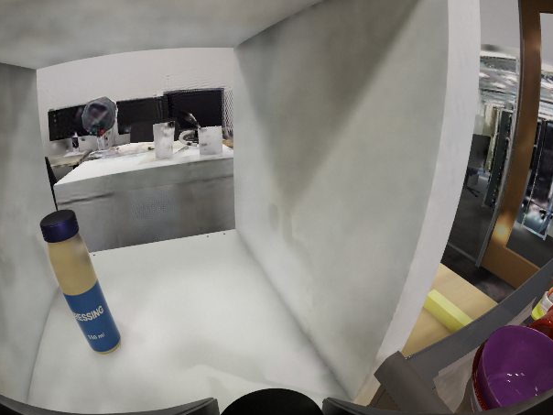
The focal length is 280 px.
Query: Is the camera more than 80mm away from point (368, 202)? Write 1 for yes and 0 for no.
Result: 1
Query: Looking at this photo, is point (251, 73) or point (233, 368) farther from where the picture was taken?
Result: Point (251, 73)
Query: How much is the distance from point (233, 368) to point (368, 202)?
Result: 211mm
Query: Quick one: depth of point (83, 172)?
Result: 628mm
Query: Where along the depth axis is point (34, 300), counting from the camera?
Result: 246mm
Query: Can you tell how much farther the camera is from point (273, 278) than from point (303, 252)?
Result: 95mm
Query: From point (83, 172), how far is point (303, 252)?
Result: 669mm
